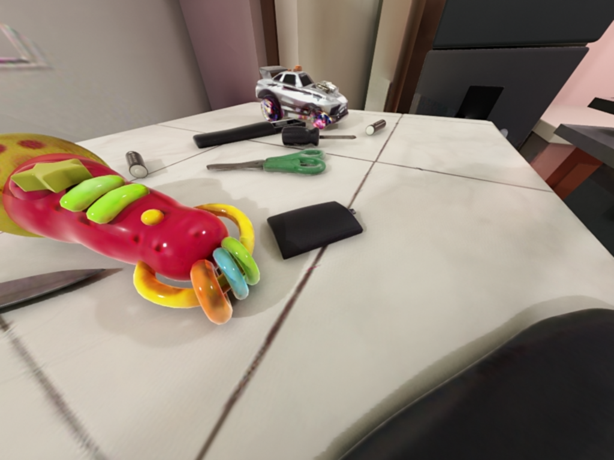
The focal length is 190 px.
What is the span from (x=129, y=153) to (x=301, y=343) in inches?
10.13

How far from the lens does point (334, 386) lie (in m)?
0.066

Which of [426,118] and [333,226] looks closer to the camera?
[333,226]

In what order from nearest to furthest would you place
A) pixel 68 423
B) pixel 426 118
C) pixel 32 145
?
pixel 68 423, pixel 32 145, pixel 426 118

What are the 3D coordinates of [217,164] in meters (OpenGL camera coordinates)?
(-0.096, 0.070, -0.199)

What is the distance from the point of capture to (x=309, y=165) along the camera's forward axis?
20.8 cm

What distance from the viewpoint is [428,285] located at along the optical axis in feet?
0.314

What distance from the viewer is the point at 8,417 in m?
0.061

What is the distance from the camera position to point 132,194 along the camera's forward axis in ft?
0.274

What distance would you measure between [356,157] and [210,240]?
195mm

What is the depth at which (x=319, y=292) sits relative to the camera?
93 mm

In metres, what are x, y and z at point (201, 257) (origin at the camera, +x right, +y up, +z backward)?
(-0.046, -0.012, -0.081)

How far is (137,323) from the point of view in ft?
0.273

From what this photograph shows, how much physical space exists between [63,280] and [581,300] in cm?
25.4

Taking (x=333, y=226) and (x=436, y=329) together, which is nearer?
(x=436, y=329)

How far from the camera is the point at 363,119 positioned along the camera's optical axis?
36.6 cm

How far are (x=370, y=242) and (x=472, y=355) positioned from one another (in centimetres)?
6.6
